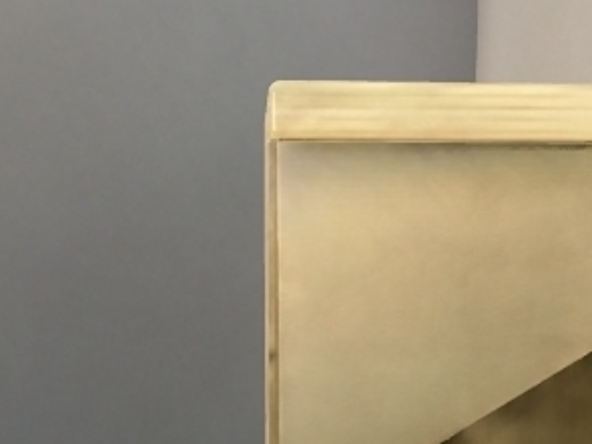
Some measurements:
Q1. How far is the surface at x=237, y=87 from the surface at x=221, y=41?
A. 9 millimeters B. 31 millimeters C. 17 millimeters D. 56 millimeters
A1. B

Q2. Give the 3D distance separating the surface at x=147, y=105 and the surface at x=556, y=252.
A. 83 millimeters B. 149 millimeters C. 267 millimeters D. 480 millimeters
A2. D

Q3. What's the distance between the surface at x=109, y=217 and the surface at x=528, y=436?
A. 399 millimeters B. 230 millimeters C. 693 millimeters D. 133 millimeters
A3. A

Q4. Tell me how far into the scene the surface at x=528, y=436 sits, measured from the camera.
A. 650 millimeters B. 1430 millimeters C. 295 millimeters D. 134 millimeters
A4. C

